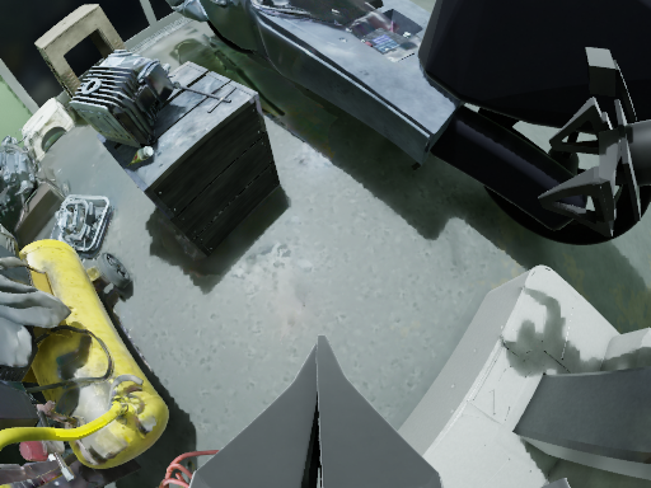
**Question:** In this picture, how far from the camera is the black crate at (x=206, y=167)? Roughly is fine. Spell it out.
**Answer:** fifty-five centimetres

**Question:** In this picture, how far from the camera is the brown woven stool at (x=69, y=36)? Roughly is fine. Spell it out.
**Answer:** sixty-four centimetres

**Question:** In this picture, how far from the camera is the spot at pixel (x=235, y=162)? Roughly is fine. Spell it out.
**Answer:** sixty-one centimetres

